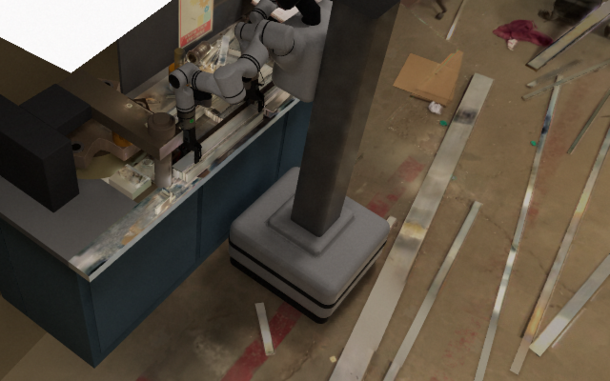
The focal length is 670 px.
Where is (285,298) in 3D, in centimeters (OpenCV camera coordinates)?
(-8.5, 46.9, 292.4)

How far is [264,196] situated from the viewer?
2962mm

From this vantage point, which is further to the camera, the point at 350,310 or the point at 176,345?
the point at 350,310

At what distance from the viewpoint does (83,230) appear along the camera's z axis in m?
2.11

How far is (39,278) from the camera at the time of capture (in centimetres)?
238.8

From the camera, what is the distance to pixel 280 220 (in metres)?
2.83

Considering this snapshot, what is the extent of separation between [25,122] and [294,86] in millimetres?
875

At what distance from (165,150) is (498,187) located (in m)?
2.15

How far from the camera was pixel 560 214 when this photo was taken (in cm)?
356.9

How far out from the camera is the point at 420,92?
13.394 ft

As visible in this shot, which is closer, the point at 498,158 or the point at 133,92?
the point at 133,92

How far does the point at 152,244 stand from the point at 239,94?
0.83 m

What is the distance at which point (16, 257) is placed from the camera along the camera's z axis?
7.861 ft

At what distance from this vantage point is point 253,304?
9.642 ft

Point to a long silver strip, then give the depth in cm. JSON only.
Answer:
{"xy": [538, 312], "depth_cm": 311.6}

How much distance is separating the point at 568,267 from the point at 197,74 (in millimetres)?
2223

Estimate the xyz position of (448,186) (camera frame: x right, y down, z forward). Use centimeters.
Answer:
(76.4, -2.3, 359.2)

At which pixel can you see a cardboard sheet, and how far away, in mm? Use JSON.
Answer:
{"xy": [426, 75], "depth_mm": 4205}

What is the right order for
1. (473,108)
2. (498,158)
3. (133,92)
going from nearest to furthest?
(133,92)
(498,158)
(473,108)
